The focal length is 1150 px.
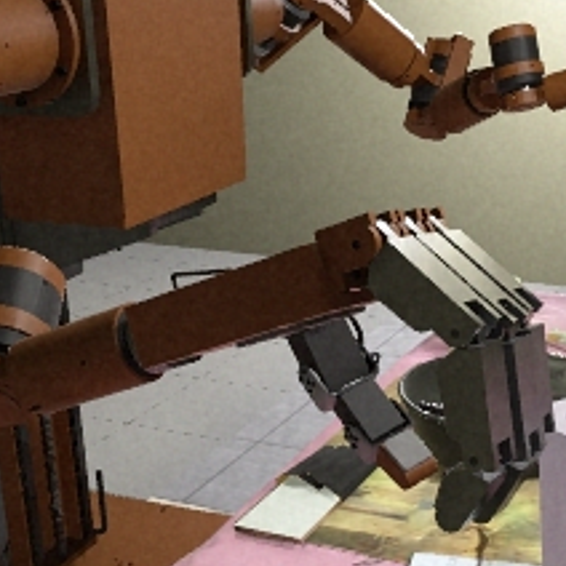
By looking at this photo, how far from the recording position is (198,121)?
1405 mm

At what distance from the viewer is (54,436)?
1661 millimetres

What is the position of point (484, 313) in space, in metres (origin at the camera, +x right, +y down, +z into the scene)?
(0.100, 0.015, 0.569)

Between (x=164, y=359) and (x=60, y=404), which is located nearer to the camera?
(x=164, y=359)

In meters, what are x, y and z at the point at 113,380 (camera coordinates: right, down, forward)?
(-0.101, 0.058, 0.694)

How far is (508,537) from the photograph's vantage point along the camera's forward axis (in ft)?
3.206

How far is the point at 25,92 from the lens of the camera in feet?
4.017

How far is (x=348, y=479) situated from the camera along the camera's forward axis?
107.7 centimetres

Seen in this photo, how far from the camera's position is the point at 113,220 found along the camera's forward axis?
1.280 m

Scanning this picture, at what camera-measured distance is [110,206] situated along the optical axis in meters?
1.277

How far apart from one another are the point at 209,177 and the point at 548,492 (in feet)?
2.765

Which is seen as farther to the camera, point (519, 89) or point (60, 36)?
point (519, 89)

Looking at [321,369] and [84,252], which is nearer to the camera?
[321,369]

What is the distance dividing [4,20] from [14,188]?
24.8 cm

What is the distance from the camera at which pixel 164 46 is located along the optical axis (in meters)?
1.322

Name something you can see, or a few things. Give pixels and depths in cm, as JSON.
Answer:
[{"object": "dark grey sheet", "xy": [343, 468], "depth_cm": 109.6}]

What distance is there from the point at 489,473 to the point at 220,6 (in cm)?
98.4

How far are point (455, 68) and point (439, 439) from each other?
2.967 ft
